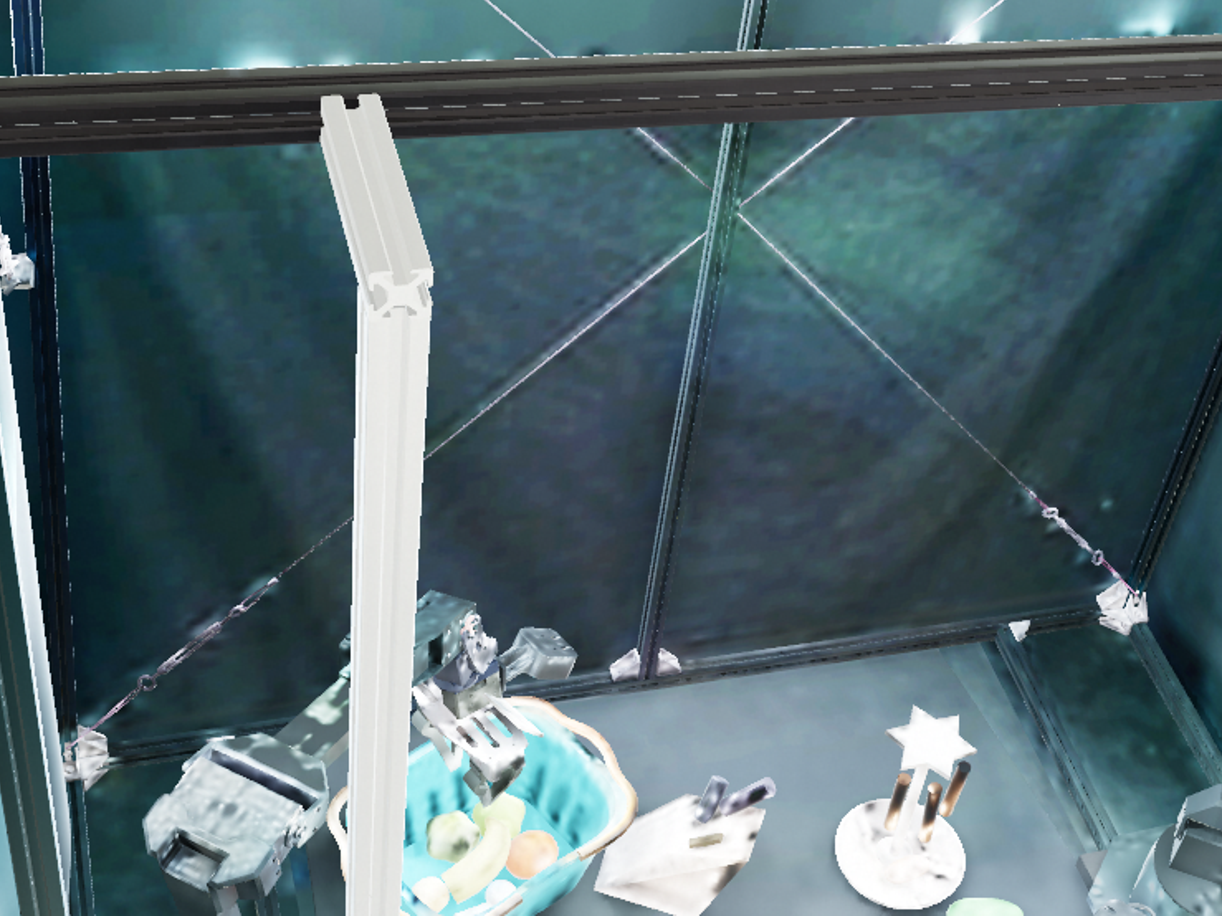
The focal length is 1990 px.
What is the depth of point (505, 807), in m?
2.001
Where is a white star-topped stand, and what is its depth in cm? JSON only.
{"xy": [916, 743], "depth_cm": 195.3}
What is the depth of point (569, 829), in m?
2.021
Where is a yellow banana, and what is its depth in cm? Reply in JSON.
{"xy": [490, 860], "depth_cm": 194.4}
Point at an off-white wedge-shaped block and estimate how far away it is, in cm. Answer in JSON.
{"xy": [652, 870], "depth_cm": 195.6}
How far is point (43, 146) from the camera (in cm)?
66.2
